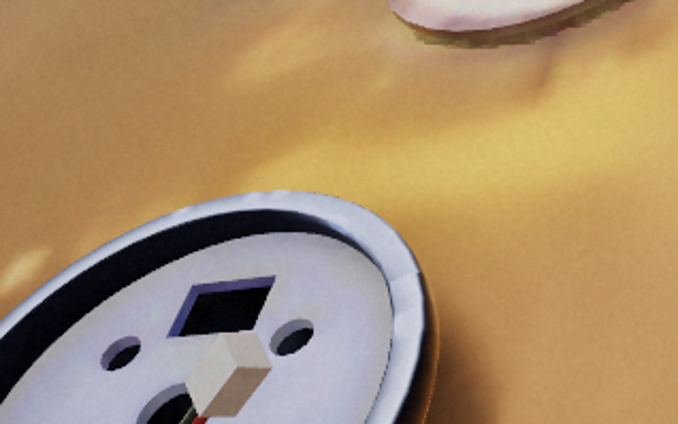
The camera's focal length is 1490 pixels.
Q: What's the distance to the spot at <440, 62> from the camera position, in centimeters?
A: 21.1 centimeters
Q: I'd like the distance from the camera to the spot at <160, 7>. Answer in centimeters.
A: 26.6 centimeters
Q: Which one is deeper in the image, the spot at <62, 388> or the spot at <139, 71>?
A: the spot at <139, 71>
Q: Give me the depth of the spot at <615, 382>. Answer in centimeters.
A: 15.1 centimeters
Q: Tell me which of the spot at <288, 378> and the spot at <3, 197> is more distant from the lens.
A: the spot at <3, 197>
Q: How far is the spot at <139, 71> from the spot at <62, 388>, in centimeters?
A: 8.7 centimeters
